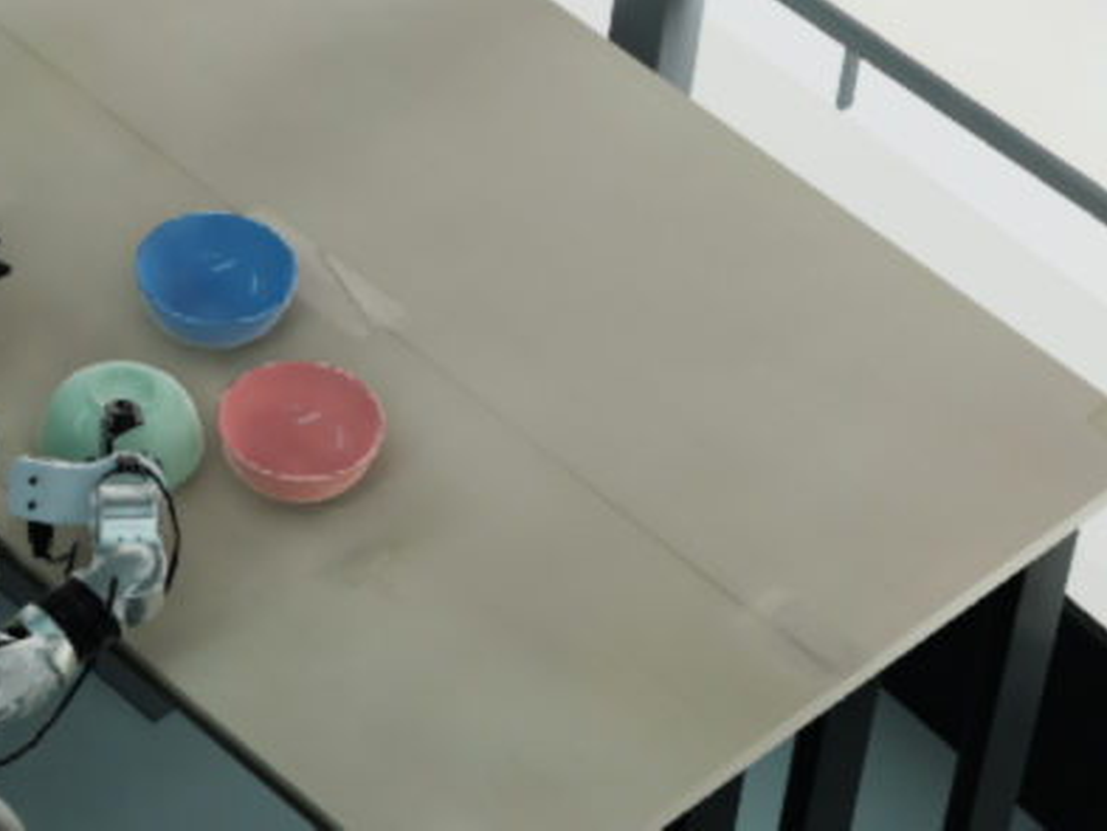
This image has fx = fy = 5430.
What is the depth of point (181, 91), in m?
4.696
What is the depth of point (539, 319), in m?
4.515
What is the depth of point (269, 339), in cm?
448.0
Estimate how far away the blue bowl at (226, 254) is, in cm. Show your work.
Actual span ≈ 12.9 cm
Opposite edges: (138, 278), (295, 278)
Span in pixels = 295 - 138 = 157 px
Distance = focal length * actual span / span in pixels = 5430 * 12.9 / 157 = 446.2 cm
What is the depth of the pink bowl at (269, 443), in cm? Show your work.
Actual span ≈ 13.2 cm
Opposite edges: (217, 430), (382, 430)
Span in pixels = 382 - 217 = 165 px
Distance = focal length * actual span / span in pixels = 5430 * 13.2 / 165 = 434.4 cm
